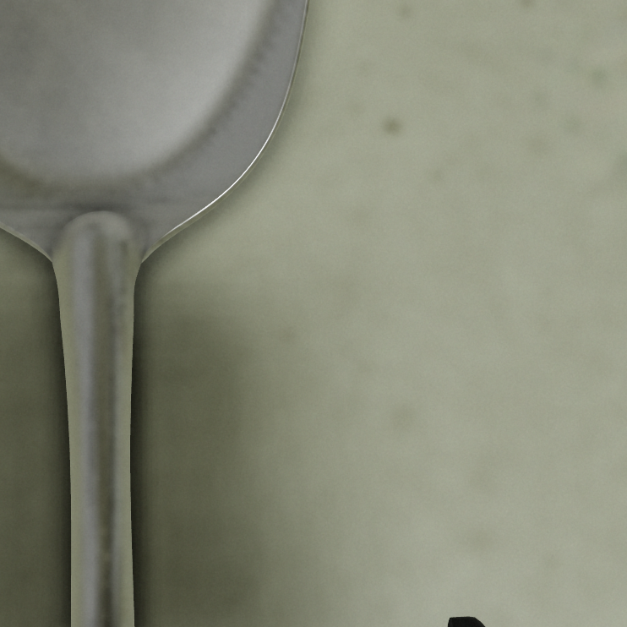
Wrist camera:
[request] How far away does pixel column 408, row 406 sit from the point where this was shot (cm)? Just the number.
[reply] 17.3
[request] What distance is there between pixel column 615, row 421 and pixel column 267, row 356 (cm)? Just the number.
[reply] 7.5
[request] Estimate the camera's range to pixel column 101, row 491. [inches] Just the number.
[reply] 6.0
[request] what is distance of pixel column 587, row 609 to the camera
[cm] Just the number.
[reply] 16.5
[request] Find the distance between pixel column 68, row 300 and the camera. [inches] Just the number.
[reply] 6.4
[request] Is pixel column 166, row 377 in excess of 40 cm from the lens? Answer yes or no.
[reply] No.
